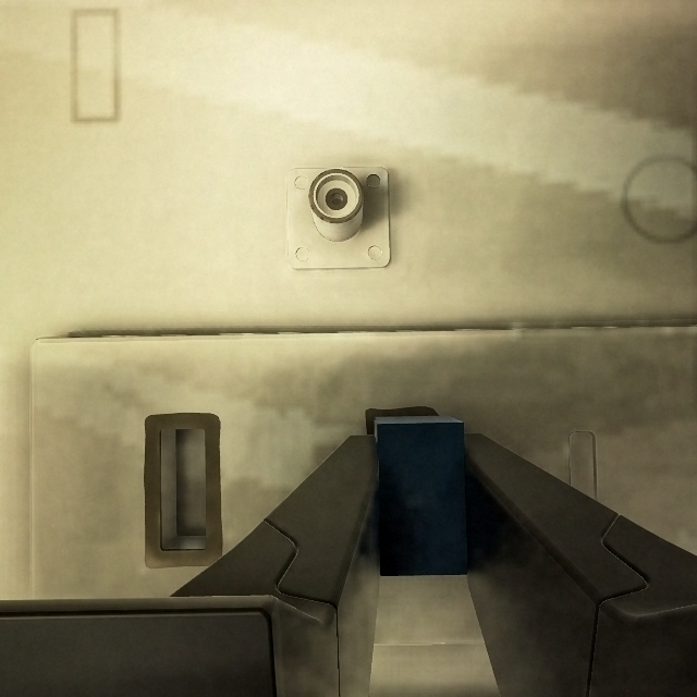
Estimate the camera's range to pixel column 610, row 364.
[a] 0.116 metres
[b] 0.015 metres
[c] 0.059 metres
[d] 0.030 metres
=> [a]
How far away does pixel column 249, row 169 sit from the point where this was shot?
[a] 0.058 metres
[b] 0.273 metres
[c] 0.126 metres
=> [c]
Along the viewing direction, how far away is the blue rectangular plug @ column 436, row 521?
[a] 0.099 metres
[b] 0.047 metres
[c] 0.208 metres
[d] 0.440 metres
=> [a]
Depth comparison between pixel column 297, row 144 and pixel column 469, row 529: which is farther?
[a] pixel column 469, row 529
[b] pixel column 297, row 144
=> [b]
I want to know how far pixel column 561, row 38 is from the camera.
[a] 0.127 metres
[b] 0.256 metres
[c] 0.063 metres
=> [a]
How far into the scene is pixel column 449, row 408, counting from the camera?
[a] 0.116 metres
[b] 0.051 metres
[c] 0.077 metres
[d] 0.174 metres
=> [a]
